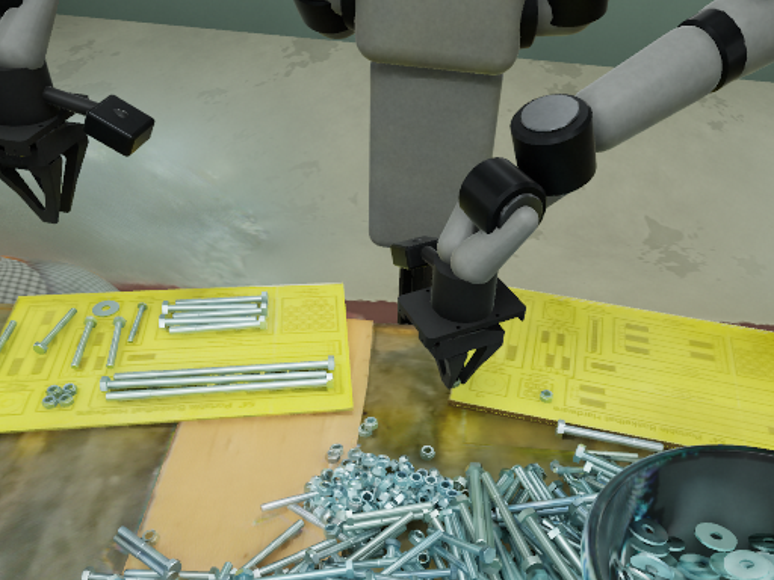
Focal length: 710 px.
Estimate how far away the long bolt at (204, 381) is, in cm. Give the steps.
Physical size: about 19.5 cm
Edges: (100, 385), (296, 379)
Apparent size = sqrt((296 - 100)^2 + (385 - 379)^2) = 196 px
Depth = focal length * physical size / apparent size = 710 * 19.5 / 196 = 70.6 cm
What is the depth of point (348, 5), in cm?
83.6
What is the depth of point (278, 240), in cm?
228.2
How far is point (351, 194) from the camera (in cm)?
254.0
